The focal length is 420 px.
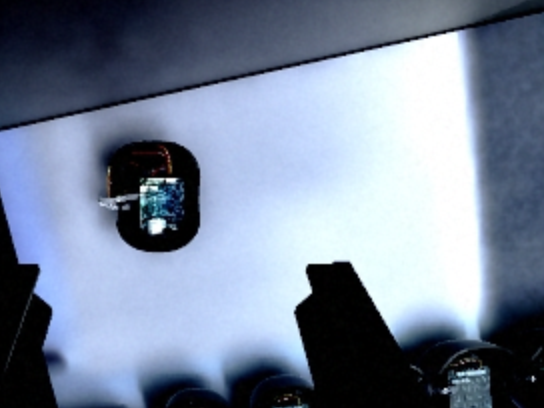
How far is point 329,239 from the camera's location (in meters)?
0.40

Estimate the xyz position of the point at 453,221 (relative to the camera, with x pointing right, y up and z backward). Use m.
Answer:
(0.155, -0.017, -0.421)

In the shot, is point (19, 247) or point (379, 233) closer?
point (19, 247)

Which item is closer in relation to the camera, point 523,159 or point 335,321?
point 335,321

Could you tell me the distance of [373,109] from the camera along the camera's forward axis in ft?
1.29

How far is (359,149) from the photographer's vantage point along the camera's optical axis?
1.300 ft

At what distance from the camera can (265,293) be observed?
1.293 feet

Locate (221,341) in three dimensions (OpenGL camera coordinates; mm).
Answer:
(-50, -131, -391)

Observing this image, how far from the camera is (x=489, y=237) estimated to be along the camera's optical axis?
0.43 metres

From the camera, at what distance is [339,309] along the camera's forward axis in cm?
11.1

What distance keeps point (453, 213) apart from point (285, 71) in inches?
7.76

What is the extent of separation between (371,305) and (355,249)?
29.8 centimetres

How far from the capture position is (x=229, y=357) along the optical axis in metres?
0.39

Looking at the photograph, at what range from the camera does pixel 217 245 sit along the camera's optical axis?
380 millimetres

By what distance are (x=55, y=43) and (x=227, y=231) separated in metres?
0.24

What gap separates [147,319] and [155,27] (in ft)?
0.90

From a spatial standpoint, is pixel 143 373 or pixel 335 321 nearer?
pixel 335 321
